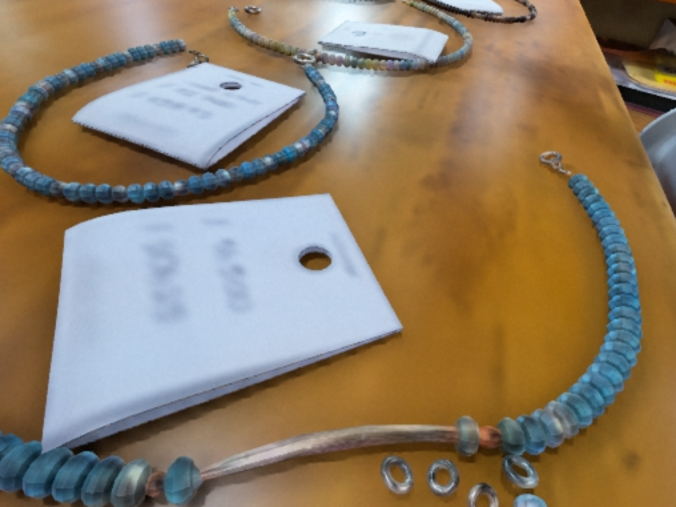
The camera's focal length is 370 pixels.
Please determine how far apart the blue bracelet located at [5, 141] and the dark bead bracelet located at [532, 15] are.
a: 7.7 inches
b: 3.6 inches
a
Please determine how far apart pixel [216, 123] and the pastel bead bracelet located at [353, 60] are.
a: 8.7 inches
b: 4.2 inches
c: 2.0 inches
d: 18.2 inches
c
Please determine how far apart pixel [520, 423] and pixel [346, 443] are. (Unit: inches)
0.8 inches
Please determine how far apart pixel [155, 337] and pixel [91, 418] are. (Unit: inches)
0.4 inches
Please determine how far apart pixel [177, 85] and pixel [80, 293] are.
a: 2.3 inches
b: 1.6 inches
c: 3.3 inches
a
